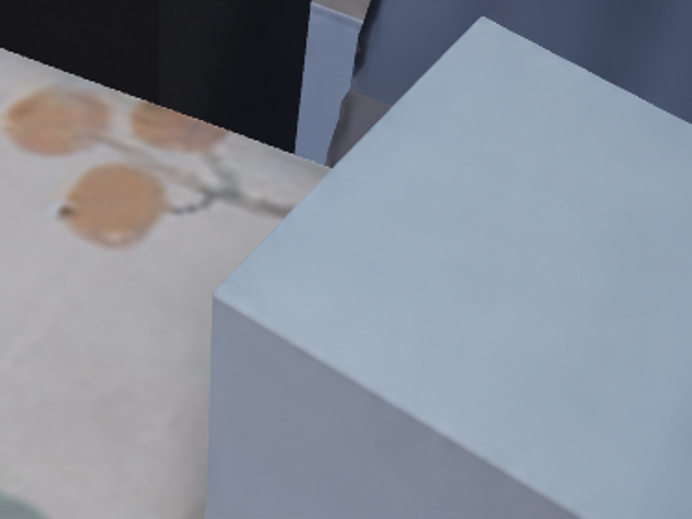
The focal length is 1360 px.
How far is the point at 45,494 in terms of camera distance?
226mm

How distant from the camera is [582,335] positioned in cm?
17.1

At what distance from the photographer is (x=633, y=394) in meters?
0.166

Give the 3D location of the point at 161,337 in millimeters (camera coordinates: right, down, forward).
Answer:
(-33, 14, 245)

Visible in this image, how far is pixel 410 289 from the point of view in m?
0.173

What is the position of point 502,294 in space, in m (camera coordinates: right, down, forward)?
(0.020, 0.005, 0.174)

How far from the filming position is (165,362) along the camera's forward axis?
241mm

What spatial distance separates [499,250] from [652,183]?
28 mm

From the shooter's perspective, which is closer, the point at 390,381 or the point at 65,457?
the point at 390,381

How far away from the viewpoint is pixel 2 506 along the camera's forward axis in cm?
22.4

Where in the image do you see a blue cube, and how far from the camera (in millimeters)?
(465, 344), 168 millimeters

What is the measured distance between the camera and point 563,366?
0.167 metres

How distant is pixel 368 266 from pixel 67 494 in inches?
3.18

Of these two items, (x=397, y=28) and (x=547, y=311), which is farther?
(x=397, y=28)

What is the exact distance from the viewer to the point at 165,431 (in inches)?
9.20

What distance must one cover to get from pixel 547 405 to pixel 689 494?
0.78 inches
